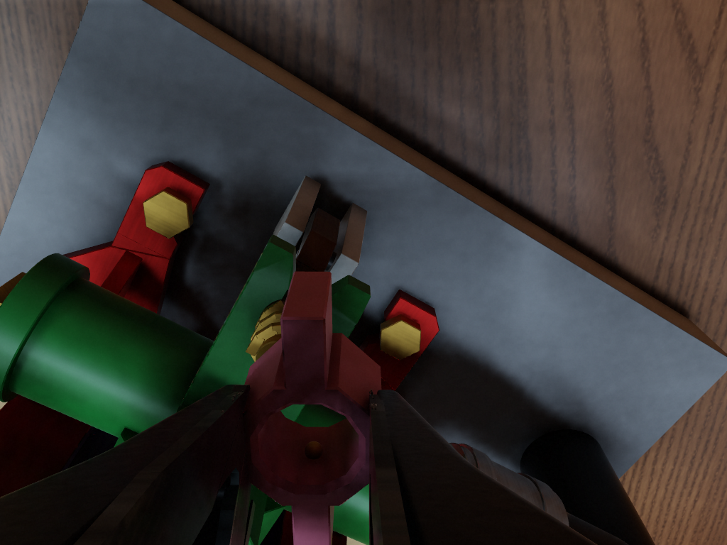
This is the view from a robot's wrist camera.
> What's the depth of the pink hollow ring near 281,444 in this frame in millimeters? Number only.
96
> Along the viewing direction, how far away is the spot at pixel 342,241 in millimeters? Number only.
173
> If I'm looking through this camera, how far away is the spot at pixel 605,429 in millimeters? Number only.
233
> Answer this for the image: the spot at pixel 126,518 closer to the camera than the spot at pixel 458,23? (yes/no)
Yes
